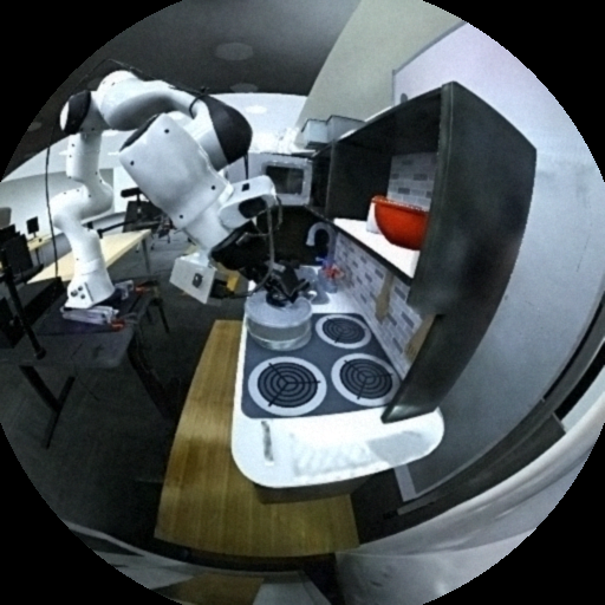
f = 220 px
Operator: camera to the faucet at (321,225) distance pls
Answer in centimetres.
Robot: 58.3
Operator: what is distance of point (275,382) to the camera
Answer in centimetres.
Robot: 31.9
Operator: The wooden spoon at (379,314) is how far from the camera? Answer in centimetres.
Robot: 44.1
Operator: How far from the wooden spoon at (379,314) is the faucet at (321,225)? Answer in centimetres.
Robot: 29.5
